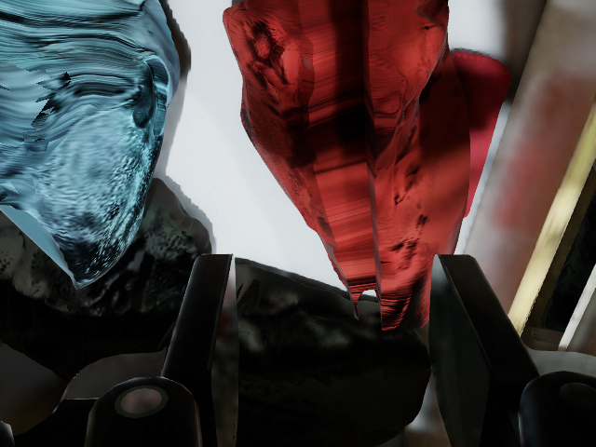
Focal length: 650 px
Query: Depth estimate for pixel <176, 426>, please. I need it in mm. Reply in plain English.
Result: About 70 mm from the camera.
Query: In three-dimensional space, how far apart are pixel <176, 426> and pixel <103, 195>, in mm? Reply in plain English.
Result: Estimated: 363 mm.
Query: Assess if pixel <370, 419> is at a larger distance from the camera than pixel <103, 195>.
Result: Yes.
